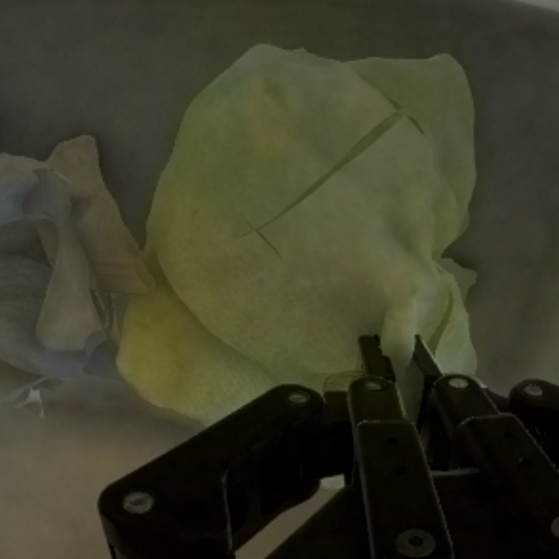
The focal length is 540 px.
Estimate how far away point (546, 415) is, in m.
0.112
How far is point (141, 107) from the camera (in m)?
0.233
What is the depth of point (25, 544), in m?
0.237
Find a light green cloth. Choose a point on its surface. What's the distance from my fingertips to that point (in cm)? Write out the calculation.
Where the fingertips would meet: at (383, 354), depth ~ 17.0 cm
Light green cloth: at (286, 170), depth ~ 15.3 cm
Forward = object depth - fingertip depth = 15.3 - 17.0 = -1.7 cm
Right of the fingertips ~ -3.1 cm
Down from the fingertips ~ -5.7 cm
Total distance = sqrt(forward**2 + right**2 + down**2) = sqrt((-1.7)**2 + (-3.1)**2 + (-5.7)**2) = 6.7 cm
